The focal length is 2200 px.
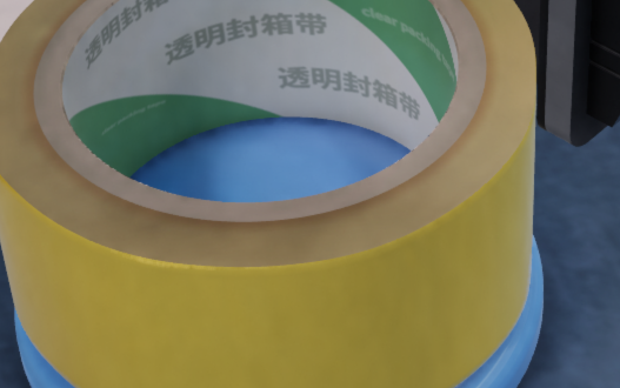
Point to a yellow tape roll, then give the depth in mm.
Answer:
(315, 292), 387 mm

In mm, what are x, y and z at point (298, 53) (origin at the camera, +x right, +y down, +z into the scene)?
(-3, -30, 471)

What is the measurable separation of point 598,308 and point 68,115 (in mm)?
117

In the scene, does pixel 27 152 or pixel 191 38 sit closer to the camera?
pixel 27 152

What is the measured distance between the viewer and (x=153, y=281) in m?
0.39

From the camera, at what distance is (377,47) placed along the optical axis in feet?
1.51

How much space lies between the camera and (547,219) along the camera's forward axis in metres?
0.47

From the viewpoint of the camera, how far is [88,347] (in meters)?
0.41

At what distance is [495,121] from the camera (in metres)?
0.41

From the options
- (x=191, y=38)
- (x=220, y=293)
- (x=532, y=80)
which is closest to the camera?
(x=220, y=293)

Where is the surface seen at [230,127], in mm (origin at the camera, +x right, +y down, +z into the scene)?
(-18, -15, 483)

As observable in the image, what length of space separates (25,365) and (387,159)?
3.55 inches

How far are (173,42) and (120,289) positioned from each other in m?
0.08

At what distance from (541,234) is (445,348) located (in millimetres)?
68

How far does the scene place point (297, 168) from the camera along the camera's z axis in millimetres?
470

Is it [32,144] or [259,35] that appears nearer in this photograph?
[32,144]

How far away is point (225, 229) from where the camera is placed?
1.278 ft

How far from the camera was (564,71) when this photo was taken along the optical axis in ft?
1.09
